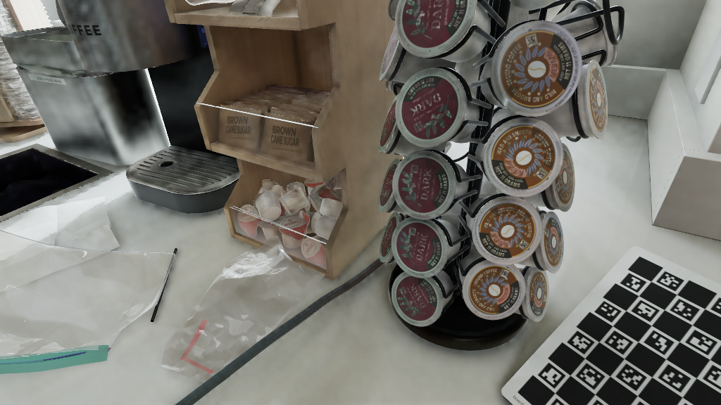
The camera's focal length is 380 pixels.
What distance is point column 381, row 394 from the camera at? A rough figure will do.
33 cm
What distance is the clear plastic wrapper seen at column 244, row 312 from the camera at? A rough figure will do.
39 cm
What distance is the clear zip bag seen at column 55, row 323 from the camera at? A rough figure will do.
35 cm
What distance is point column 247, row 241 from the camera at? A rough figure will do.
50 cm
